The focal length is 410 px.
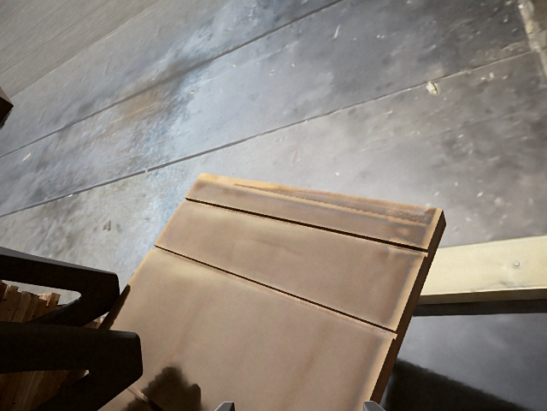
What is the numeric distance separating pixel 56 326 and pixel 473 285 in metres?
0.201

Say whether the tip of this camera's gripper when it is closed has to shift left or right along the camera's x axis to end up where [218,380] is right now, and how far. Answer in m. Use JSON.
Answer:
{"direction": "left", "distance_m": 0.024}

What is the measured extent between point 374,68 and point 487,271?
0.719 ft

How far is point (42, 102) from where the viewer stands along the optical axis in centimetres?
86.4

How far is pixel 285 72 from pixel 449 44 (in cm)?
17.0

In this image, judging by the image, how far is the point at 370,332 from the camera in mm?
116

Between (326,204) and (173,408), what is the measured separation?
8.6 cm

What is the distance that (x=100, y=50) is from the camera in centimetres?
82.0

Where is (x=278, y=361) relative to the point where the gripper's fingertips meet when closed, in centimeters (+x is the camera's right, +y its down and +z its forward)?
(-0.5, -0.8, 1.9)

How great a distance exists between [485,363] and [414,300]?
0.132 meters

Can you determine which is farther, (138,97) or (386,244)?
(138,97)

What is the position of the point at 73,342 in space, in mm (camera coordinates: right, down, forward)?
(-56, 38, 113)

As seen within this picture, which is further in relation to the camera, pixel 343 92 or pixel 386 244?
pixel 343 92

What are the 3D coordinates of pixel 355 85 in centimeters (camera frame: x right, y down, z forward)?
(7.5, -11.0, 37.2)

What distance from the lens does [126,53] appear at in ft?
2.403

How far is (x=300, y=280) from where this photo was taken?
0.137 meters

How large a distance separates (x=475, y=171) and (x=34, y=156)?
2.406 feet

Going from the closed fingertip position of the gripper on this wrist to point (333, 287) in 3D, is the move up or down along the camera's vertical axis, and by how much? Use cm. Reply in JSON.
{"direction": "up", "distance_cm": 3.0}

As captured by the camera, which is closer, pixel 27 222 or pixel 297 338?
pixel 297 338

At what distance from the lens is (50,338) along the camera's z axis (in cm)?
11.0

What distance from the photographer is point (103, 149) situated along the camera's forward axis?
1.947 ft

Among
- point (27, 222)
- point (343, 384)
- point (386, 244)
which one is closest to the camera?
point (343, 384)

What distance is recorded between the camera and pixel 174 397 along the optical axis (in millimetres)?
134

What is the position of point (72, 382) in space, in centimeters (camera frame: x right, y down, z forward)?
(-7.9, 6.9, 16.0)

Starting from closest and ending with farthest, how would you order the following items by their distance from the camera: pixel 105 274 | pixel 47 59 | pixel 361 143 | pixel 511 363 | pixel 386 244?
pixel 386 244 → pixel 105 274 → pixel 511 363 → pixel 361 143 → pixel 47 59

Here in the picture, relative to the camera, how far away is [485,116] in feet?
0.940

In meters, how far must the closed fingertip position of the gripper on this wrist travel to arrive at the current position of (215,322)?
0.049
